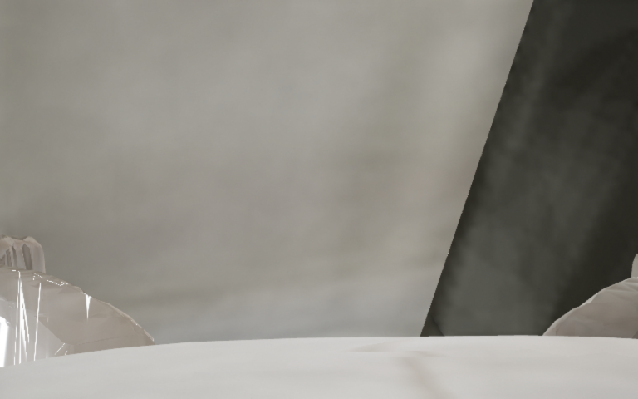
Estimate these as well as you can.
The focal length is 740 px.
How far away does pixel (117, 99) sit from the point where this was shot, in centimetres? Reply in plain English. In this image, the depth of pixel (117, 99) is roughly 12.8 cm.
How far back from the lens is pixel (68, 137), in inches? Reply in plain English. The estimated depth of pixel (68, 137) from the camera is 5.1 in.
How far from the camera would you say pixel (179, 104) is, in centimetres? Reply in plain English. Relative to the camera, pixel (179, 104) sits at a depth of 13.3 cm.
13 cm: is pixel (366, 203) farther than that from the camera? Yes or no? yes
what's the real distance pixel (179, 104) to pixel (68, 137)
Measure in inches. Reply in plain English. Straight-line distance, pixel (179, 104) to pixel (68, 137): 0.8 in.
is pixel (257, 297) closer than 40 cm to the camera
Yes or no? yes
